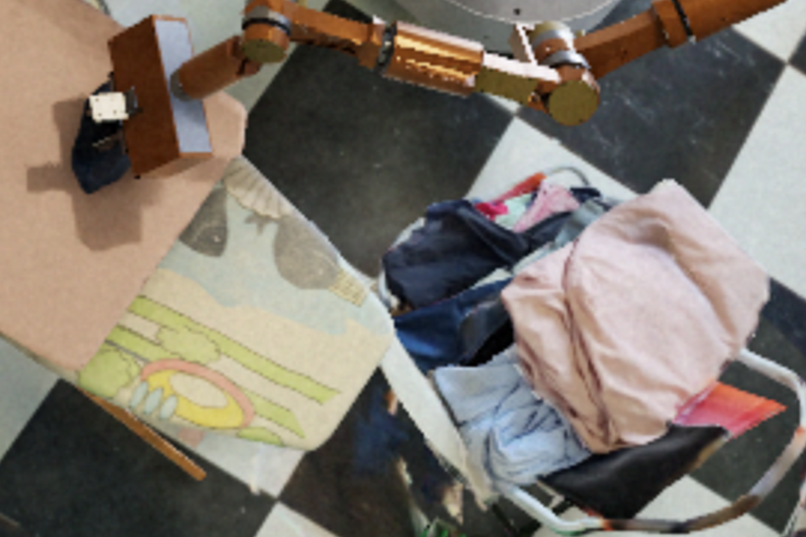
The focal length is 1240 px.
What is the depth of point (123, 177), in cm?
144.4
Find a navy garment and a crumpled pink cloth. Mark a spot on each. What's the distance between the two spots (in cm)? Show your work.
Navy garment: at (461, 228), depth: about 198.1 cm
Crumpled pink cloth: at (637, 267), depth: about 185.7 cm
Offset in the image plane: about 27.9 cm
Depth offset = 198.1 - 185.7 = 12.4 cm
Straight-line distance = sqrt(offset in the image plane^2 + depth offset^2) = sqrt(27.9^2 + 12.4^2) = 30.5 cm
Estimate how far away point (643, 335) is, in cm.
181.0
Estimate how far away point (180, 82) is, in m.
1.27
